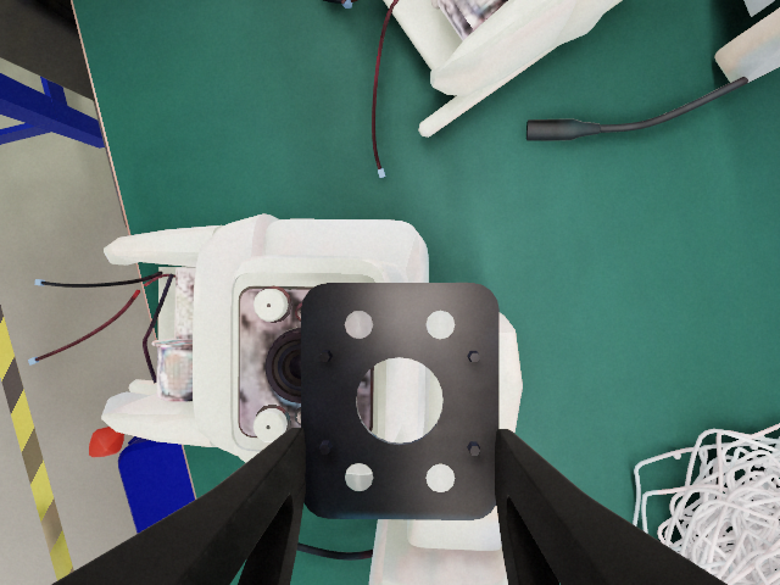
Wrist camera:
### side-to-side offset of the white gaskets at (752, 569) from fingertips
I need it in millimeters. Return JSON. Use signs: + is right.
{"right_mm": 165}

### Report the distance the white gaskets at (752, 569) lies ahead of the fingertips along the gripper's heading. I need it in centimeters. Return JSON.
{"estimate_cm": 7.1}

